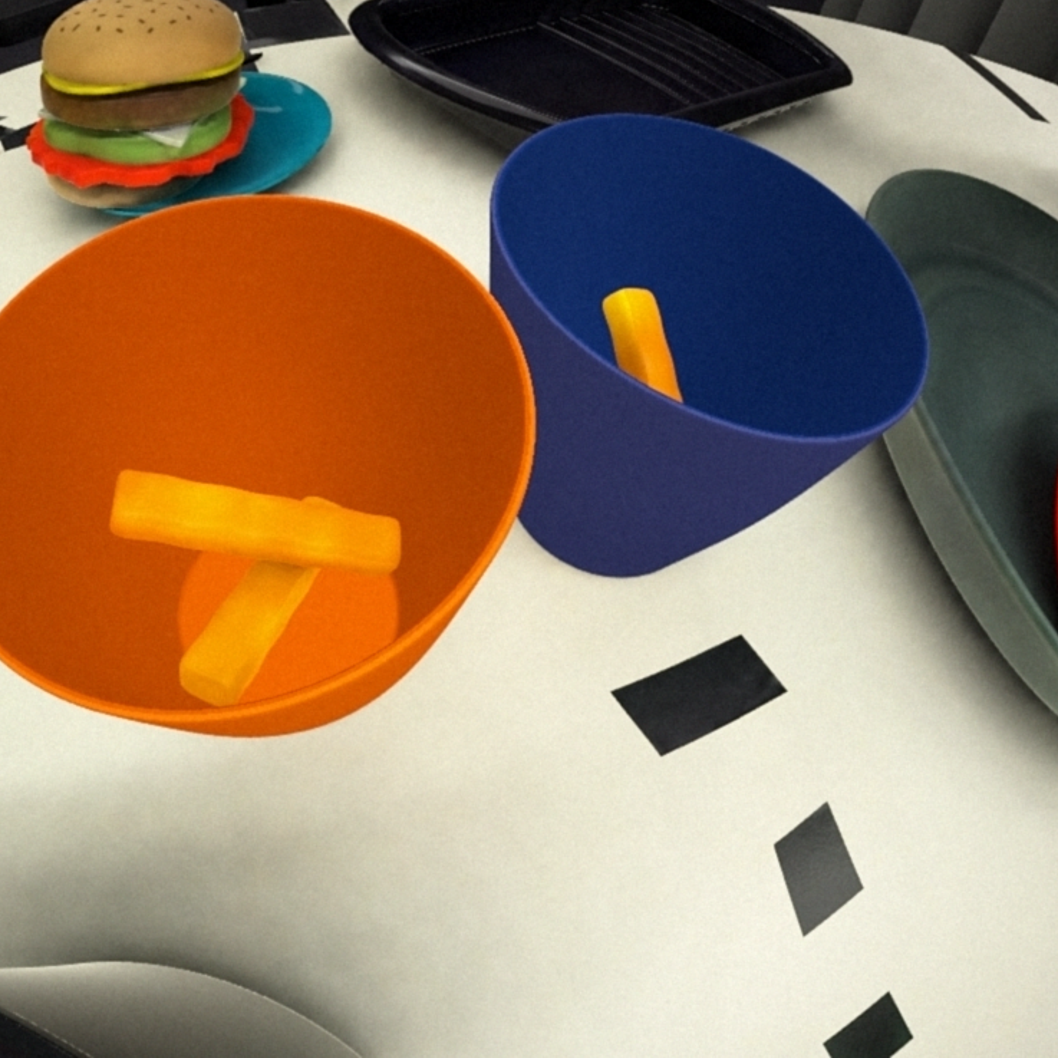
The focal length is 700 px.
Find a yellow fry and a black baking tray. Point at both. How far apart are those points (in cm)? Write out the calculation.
Yellow fry: pixel (270, 530), depth ≈ 12.2 cm
Black baking tray: pixel (679, 26), depth ≈ 31.5 cm
Gap across the image ≈ 32.4 cm
Depth gap = 31.5 - 12.2 = 19.3 cm
Total distance = √(gap across the image² + depth gap²) = √(32.4² + 19.3²) = 37.7 cm
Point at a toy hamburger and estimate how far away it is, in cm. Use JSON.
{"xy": [181, 59], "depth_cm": 16.3}
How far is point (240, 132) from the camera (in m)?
0.203
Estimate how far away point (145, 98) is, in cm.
16.7
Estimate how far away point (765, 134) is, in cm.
26.8
